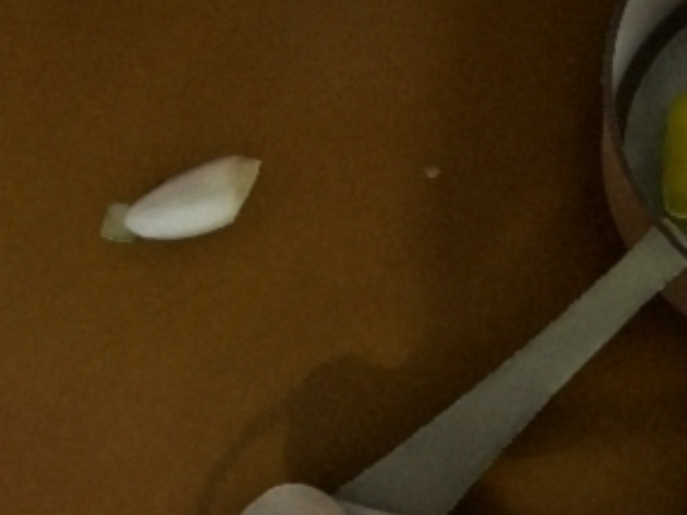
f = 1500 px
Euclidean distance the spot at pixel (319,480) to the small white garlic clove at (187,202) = 5.7 cm.
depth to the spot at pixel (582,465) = 26.9 cm.
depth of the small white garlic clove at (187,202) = 28.0 cm.
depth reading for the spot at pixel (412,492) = 24.5 cm.
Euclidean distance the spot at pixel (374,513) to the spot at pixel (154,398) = 5.2 cm.
